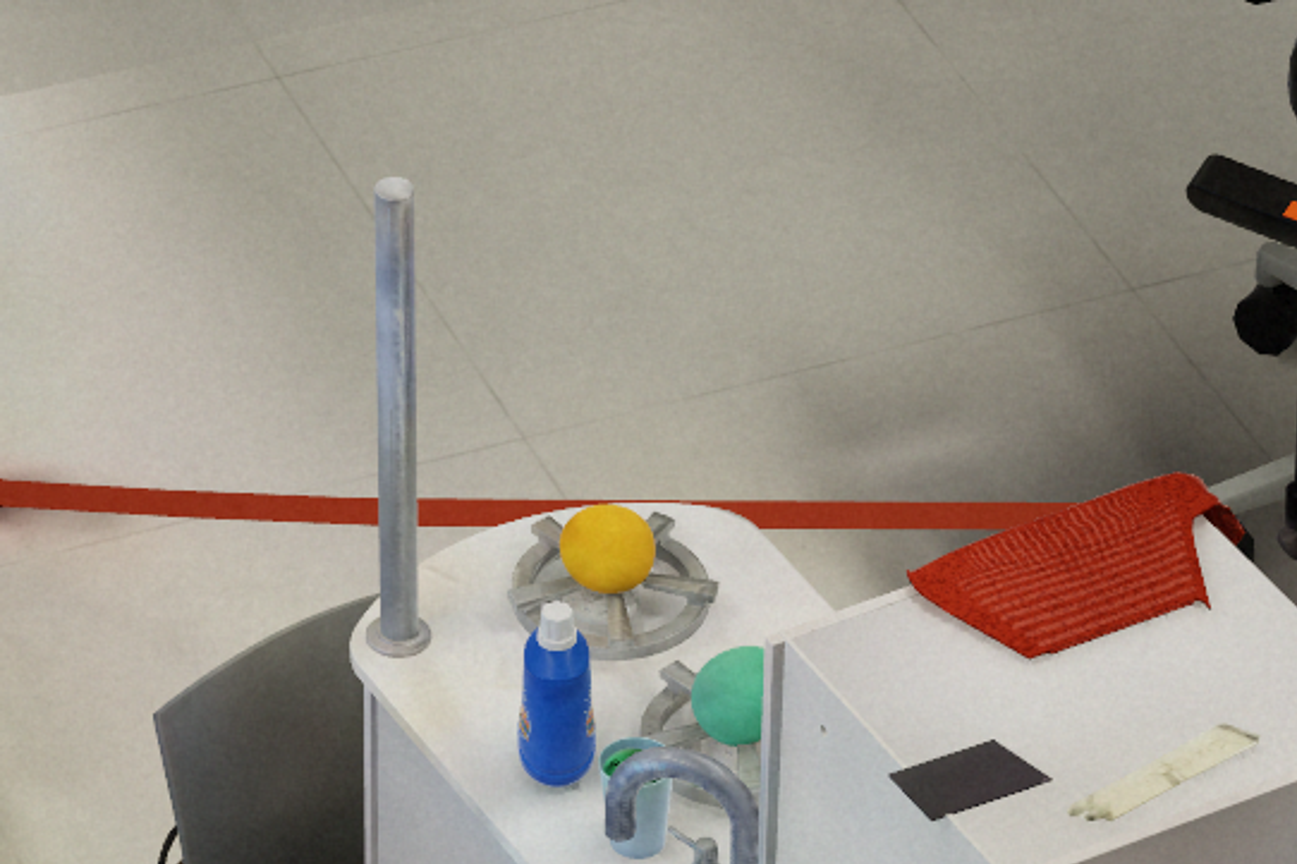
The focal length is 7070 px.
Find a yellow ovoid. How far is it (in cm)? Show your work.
Pixel: (625, 561)
Endpoints: (559, 549), (655, 549)
Apparent size = 655 - 559 = 96 px
Actual size ≈ 6.3 cm
Distance from the camera = focal length * actual size / apparent size = 7070 * 6.3 / 96 = 464.0 cm
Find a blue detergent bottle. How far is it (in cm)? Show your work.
Pixel: (553, 762)
Endpoints: (519, 707), (592, 707)
Apparent size = 592 - 519 = 73 px
Actual size ≈ 4.7 cm
Distance from the camera = focal length * actual size / apparent size = 7070 * 4.7 / 73 = 455.2 cm
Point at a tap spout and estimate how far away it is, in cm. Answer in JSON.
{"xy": [625, 810], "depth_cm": 435.9}
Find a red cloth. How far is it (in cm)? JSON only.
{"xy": [1145, 544], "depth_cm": 414.6}
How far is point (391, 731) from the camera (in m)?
4.637
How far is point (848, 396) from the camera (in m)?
6.340
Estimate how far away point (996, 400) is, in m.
6.344
